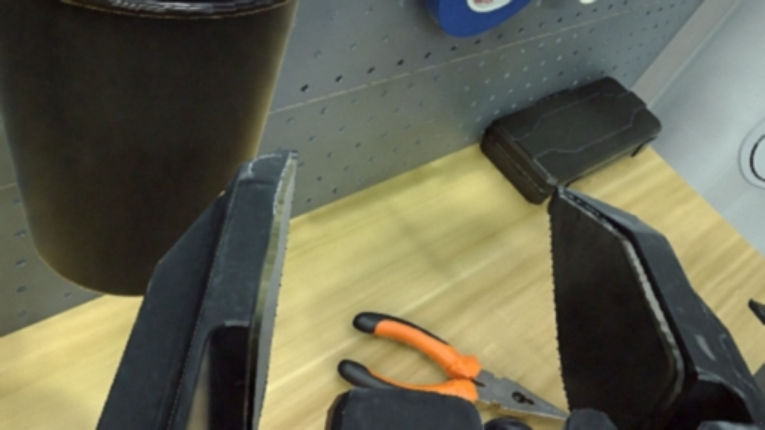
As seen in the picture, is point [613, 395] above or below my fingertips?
Point [613, 395] appears below the fingertips in the picture.
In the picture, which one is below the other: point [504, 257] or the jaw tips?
Point [504, 257] appears below the jaw tips in the picture.
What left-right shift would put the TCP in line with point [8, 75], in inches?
It's 3.5 in to the left.
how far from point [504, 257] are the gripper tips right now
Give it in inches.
roughly 17.4 in
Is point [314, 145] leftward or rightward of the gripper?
Left for point [314, 145].
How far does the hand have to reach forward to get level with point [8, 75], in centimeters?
I'd say 3.2 cm.
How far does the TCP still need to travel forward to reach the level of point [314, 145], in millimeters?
It's 271 mm.
